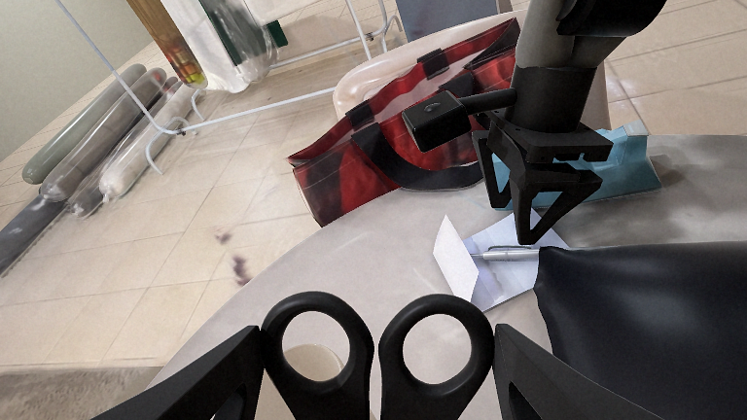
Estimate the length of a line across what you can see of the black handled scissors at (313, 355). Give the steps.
Real size ≈ 3.0 cm
Edges: (260, 355), (373, 355)
Apparent size = 373 − 260 = 113 px
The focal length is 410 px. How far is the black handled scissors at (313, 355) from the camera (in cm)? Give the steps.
Distance = focal length × real size ÷ apparent size = 410 × 3.0 ÷ 113 = 10.9 cm
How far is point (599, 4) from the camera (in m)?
0.233
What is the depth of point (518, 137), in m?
0.301
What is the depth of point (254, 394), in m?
0.105
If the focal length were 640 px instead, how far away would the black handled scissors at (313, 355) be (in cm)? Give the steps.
Distance = focal length × real size ÷ apparent size = 640 × 3.0 ÷ 113 = 17.0 cm
